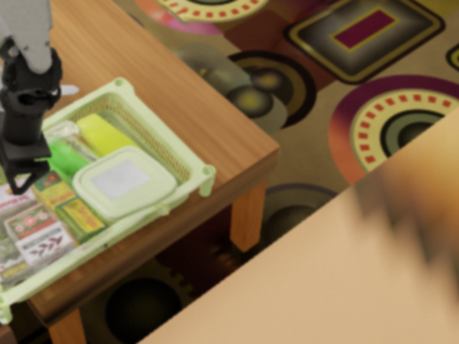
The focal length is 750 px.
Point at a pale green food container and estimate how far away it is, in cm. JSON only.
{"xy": [130, 174], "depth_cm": 122.6}
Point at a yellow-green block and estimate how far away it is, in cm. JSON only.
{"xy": [100, 138], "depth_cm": 129.8}
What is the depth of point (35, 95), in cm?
108.2
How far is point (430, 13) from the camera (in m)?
2.106
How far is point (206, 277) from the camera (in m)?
1.527
